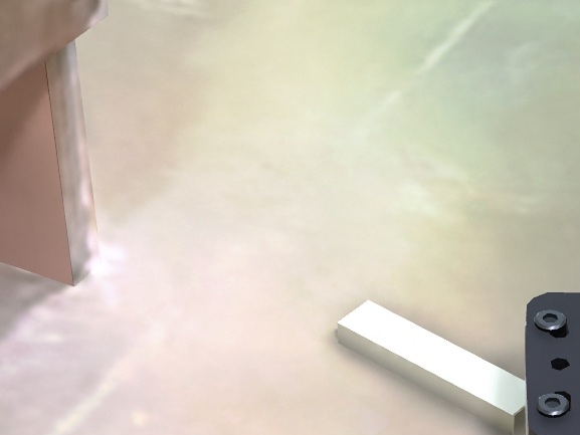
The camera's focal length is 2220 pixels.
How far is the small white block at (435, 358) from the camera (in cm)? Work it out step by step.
Real span ≈ 1.9 cm
Opposite edges: (420, 387), (446, 339)
Span in pixels = √((446 - 420)² + (387 - 339)²) = 55 px
Depth = focal length · real span / span in pixels = 2220 · 1.9 / 55 = 76.7 cm
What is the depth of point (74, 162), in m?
0.76
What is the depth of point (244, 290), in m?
0.78
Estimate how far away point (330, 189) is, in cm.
82.8
